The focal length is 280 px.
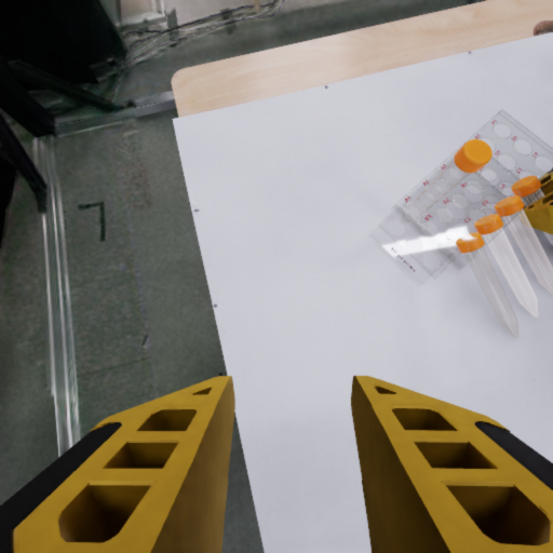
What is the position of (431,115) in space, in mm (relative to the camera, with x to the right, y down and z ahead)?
(195, -203, 350)

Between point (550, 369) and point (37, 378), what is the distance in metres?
1.28

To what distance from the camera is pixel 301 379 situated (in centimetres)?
27.9

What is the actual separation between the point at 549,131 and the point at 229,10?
4.968 ft

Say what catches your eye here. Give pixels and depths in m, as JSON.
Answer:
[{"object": "orange capped tube", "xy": [528, 300], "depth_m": 0.280}]

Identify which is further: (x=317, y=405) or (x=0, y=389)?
(x=0, y=389)

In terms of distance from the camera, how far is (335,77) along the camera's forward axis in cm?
38.9

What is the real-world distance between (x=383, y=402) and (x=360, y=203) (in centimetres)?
28.9

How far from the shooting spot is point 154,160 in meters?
1.12

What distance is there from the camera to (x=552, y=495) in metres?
0.04

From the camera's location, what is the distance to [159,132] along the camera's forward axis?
1.15 m

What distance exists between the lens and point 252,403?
274 mm

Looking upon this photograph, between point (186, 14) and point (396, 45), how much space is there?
1.41m

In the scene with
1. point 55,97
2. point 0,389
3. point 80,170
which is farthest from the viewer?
point 55,97

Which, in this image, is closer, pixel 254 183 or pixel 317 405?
pixel 317 405

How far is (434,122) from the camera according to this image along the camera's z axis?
1.139 feet

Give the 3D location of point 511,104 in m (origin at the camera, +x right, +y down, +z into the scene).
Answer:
(0.298, -0.218, 0.352)

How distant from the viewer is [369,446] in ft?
0.23
